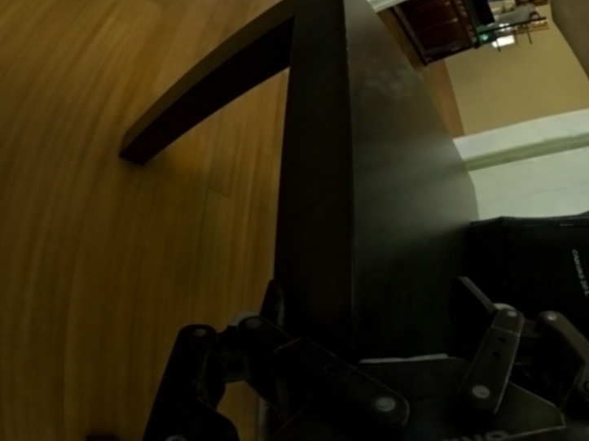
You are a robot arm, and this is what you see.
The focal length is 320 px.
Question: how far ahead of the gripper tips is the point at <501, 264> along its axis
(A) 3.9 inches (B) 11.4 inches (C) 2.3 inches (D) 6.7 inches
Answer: (D)

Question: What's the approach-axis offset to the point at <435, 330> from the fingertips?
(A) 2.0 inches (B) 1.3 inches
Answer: (A)

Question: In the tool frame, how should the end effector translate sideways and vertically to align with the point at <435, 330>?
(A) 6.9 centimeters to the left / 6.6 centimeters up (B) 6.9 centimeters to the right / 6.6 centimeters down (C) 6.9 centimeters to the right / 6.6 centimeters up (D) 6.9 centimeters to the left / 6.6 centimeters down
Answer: (B)

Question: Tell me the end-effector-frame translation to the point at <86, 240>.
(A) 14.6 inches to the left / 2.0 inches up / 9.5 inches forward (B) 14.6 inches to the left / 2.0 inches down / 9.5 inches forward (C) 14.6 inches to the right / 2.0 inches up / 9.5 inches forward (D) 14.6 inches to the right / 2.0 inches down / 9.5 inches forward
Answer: (B)

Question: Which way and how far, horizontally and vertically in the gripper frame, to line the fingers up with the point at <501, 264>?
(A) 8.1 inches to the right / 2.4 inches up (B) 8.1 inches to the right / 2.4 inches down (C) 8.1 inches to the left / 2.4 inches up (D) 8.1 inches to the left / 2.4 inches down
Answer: (B)

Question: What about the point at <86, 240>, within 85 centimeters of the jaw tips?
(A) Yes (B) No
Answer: (A)

